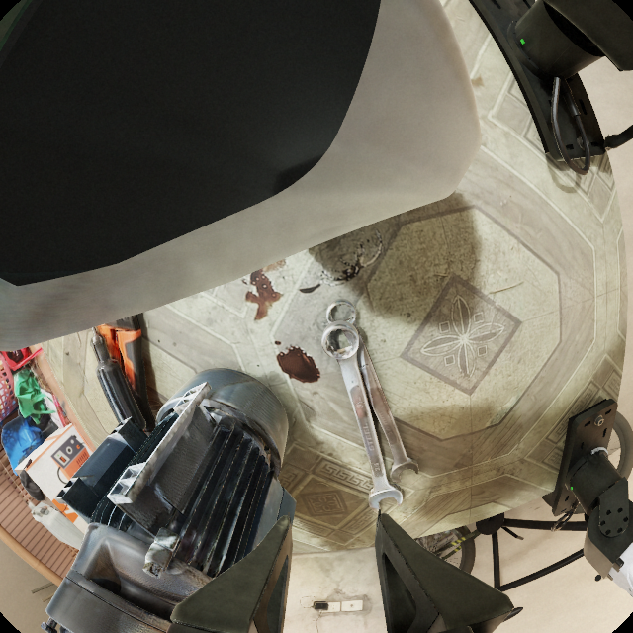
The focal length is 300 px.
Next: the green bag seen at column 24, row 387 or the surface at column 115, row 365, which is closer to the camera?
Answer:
The surface at column 115, row 365.
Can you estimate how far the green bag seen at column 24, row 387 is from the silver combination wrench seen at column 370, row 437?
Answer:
About 146.5 cm.
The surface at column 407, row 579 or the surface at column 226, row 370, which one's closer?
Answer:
The surface at column 407, row 579.
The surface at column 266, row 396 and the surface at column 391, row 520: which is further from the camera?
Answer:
The surface at column 266, row 396.
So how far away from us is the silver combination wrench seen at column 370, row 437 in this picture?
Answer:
About 25.6 cm.
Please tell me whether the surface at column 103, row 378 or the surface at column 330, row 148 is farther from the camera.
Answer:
The surface at column 103, row 378.
